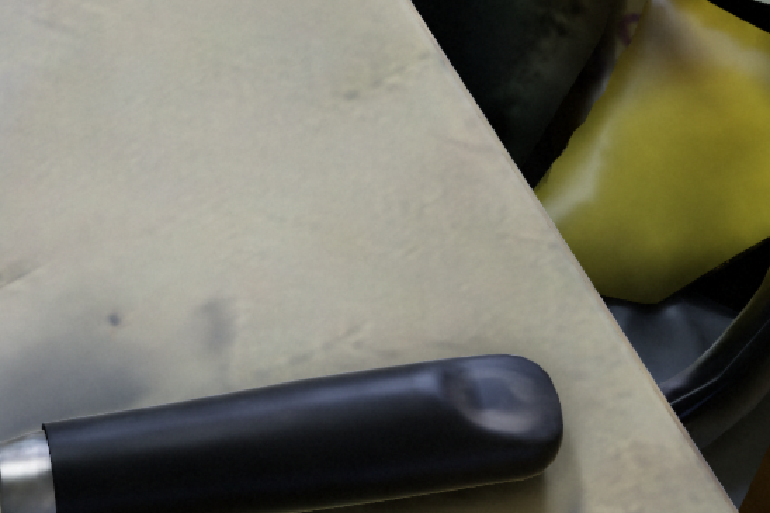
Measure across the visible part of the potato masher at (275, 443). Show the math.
Physical span ≈ 2.9 cm
Edges: (267, 385), (286, 512)
Apparent span = sqrt((286 - 267)^2 + (512 - 385)^2) = 128 px
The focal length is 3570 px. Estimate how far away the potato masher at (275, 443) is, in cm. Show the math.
Depth = focal length * physical span / apparent span = 3570 * 2.9 / 128 = 80.9 cm
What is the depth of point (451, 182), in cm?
84.7
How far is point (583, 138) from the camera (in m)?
1.251
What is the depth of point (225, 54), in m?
0.856
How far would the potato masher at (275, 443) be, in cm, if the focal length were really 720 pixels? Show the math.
Depth = focal length * physical span / apparent span = 720 * 2.9 / 128 = 16.3 cm
